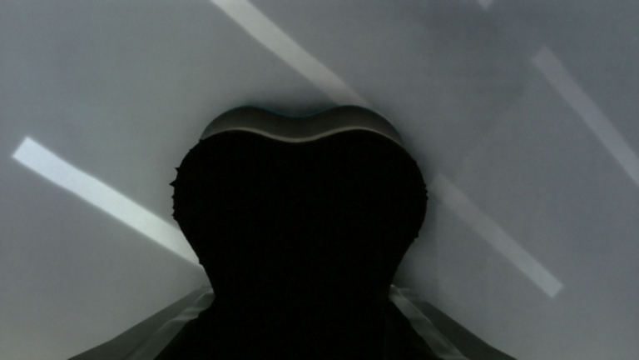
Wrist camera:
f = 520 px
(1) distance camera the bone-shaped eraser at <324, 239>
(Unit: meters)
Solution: 0.083 meters.
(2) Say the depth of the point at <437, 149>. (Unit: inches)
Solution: 3.9 inches.
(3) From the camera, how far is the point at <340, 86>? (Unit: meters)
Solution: 0.097 meters.
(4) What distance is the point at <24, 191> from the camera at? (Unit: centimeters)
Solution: 10.4 centimeters.
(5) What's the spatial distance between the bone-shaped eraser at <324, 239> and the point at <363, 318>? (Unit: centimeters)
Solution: 1.6 centimeters.
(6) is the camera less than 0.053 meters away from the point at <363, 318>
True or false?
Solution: False.
